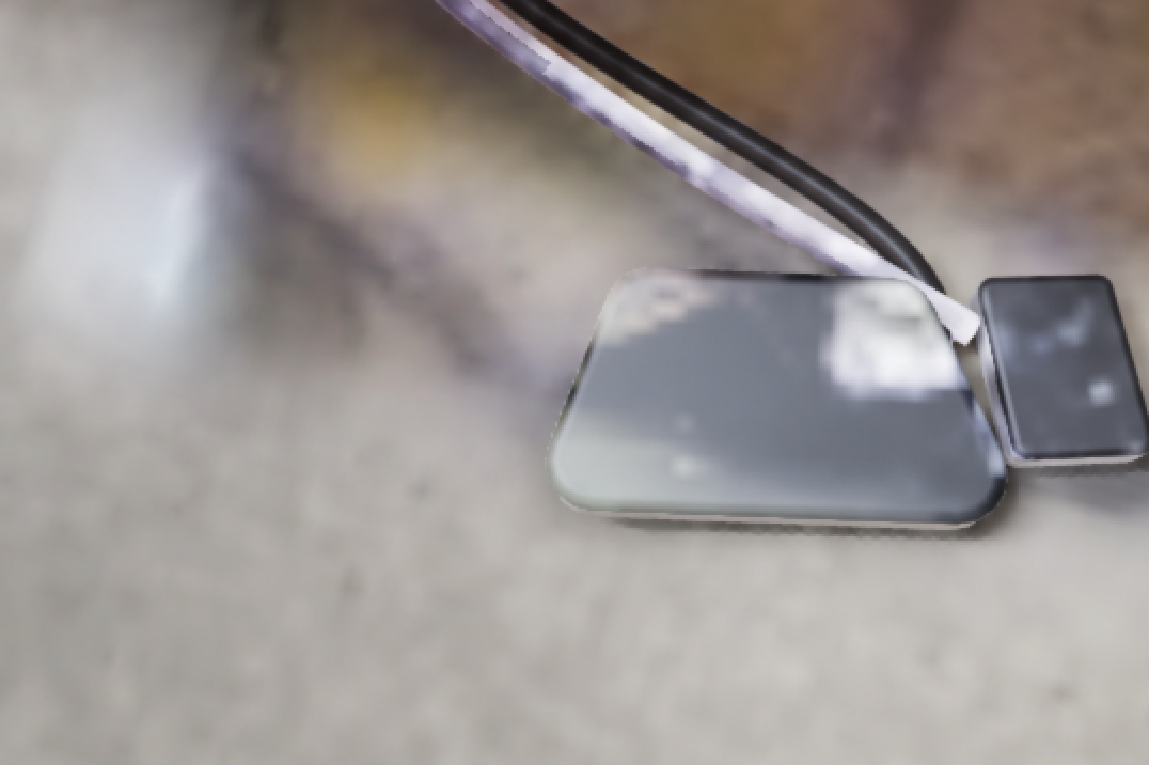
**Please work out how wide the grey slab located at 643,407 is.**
6.2 cm

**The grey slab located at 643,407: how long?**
9.9 cm

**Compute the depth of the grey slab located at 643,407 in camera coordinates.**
49.0 cm

